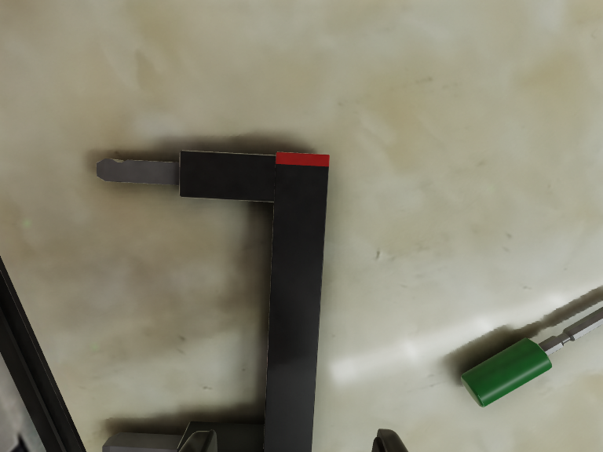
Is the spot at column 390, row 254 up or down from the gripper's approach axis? Up.
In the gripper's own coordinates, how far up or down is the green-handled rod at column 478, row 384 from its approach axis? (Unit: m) Down: 0.018 metres.
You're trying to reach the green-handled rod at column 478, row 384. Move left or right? Right.
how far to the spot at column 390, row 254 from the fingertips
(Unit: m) 0.079 metres.
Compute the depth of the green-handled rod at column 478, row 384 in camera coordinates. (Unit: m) 0.135 metres.
